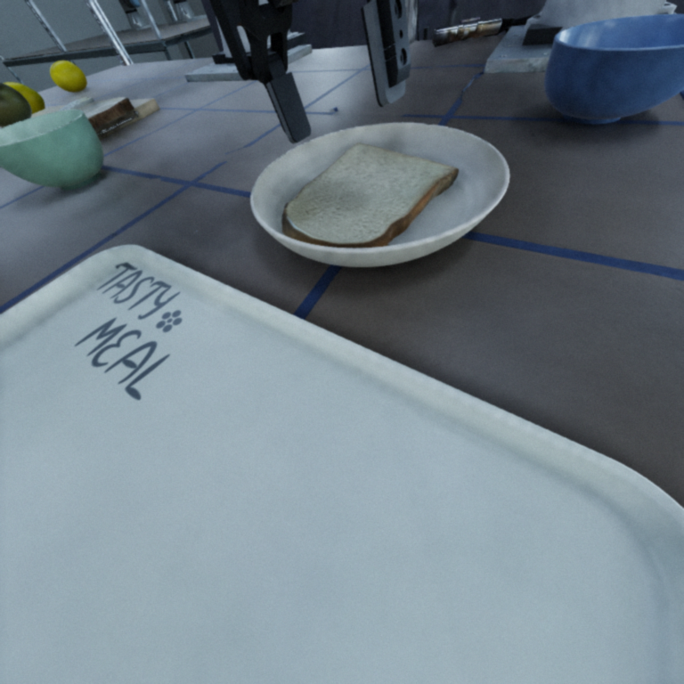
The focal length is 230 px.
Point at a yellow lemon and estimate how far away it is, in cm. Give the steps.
Location: (77, 83)
Endpoints: (58, 86), (78, 66)
Span in pixels = sqrt((78 - 58)**2 + (86 - 66)**2) = 28 px
Actual span ~ 8.5 cm
Depth = focal length * actual span / span in pixels = 230 * 8.5 / 28 = 69.8 cm
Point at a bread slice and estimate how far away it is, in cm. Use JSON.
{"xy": [358, 210], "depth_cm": 18.0}
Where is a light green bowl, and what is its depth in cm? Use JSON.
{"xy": [28, 148], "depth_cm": 25.7}
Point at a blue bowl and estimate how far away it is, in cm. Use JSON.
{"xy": [598, 80], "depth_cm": 20.9}
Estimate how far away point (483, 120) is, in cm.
28.6
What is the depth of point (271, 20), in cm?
14.8
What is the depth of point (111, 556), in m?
0.095
